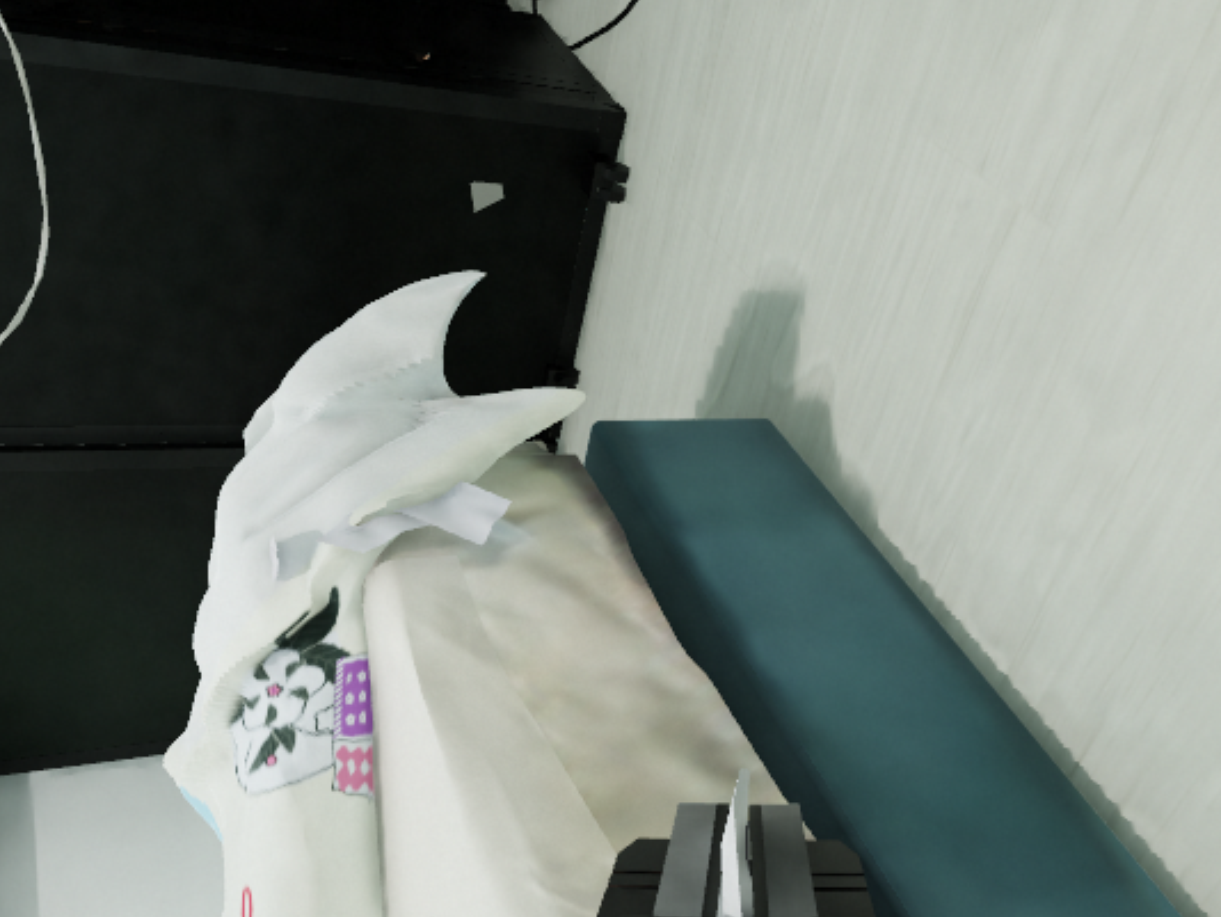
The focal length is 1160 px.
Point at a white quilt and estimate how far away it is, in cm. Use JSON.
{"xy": [330, 449], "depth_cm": 86.9}
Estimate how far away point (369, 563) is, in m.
0.823
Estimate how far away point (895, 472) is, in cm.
103.5
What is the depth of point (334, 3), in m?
1.452
